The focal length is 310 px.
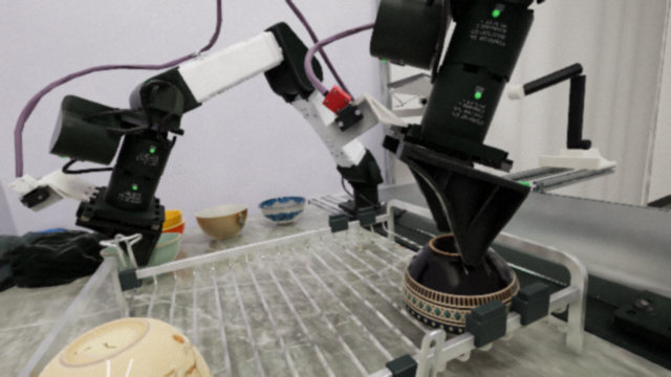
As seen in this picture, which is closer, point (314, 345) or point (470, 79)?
point (470, 79)

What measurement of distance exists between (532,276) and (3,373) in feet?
2.097

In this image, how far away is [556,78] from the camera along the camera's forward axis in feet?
3.297

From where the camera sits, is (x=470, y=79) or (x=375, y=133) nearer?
(x=470, y=79)

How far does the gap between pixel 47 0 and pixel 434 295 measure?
0.968 metres

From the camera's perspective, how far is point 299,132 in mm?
985

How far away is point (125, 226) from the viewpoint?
0.423m

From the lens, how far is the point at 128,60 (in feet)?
2.471

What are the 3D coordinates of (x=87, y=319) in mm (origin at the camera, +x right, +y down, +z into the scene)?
(-337, 179, 416)

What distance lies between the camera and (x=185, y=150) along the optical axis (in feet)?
2.765

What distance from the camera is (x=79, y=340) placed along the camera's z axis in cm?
19.3

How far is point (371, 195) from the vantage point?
738 mm

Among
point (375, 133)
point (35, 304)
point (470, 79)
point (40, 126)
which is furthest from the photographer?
point (375, 133)

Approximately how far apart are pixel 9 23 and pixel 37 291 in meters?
0.573

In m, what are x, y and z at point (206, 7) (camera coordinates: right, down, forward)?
(-0.345, -0.482, 0.814)

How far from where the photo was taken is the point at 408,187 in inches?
42.25

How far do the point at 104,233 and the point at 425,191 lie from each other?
0.427m
